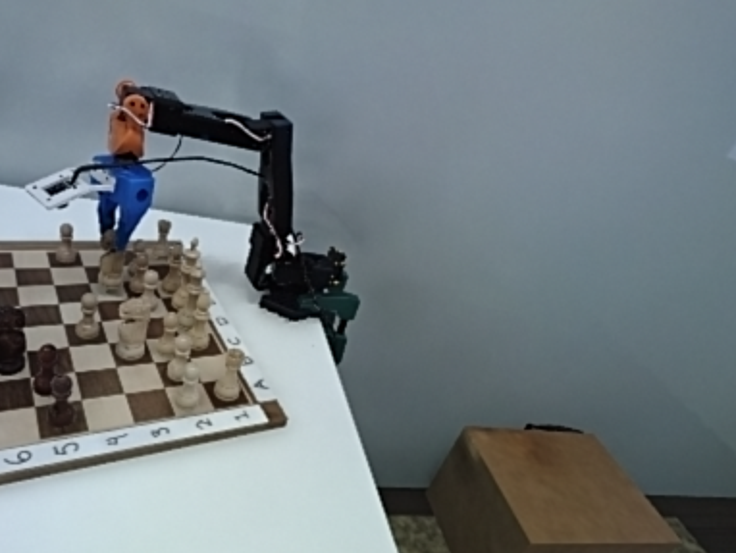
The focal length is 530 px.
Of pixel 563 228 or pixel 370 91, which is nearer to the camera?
pixel 370 91

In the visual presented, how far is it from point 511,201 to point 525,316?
0.306 metres

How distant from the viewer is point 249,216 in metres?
0.933

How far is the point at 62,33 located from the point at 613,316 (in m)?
1.254

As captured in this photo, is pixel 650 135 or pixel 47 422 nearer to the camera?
pixel 47 422

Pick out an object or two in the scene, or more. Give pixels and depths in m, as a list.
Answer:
- dark knight (10, 353): 0.442 m
- light tan knight (112, 268): 0.585 m

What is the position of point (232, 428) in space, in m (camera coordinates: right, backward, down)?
(-0.134, -0.493, 0.149)

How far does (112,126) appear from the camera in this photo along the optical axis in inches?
20.40

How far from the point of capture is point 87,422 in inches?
17.26

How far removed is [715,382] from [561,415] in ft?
1.444

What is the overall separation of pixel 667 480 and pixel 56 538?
1.934m

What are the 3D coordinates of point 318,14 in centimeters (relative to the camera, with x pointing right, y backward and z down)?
(-7.9, -80.0, -38.8)

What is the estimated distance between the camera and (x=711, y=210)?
1230 mm

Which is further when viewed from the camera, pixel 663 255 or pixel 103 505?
pixel 663 255

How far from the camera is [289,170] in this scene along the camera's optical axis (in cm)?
60.9

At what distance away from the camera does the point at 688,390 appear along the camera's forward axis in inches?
61.84

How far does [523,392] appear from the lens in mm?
1397

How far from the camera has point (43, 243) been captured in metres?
0.649
